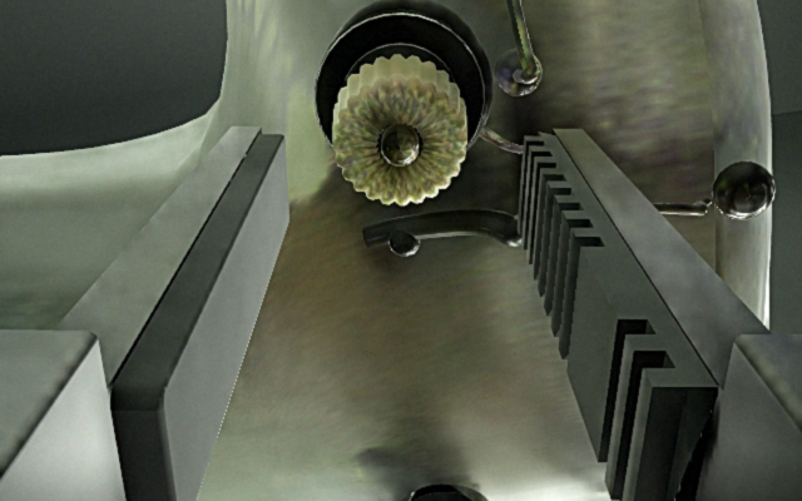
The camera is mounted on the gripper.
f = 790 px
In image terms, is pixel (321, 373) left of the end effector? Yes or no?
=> yes
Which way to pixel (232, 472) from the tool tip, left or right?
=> left
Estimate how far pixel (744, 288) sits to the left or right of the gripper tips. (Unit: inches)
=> right by 2.3 inches
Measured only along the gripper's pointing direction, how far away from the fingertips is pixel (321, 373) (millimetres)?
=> 25 millimetres
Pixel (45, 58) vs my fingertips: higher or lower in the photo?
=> higher
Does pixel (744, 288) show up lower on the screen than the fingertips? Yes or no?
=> yes
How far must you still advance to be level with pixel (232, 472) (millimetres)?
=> 27 millimetres
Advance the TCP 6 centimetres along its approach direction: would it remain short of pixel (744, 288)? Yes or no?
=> no
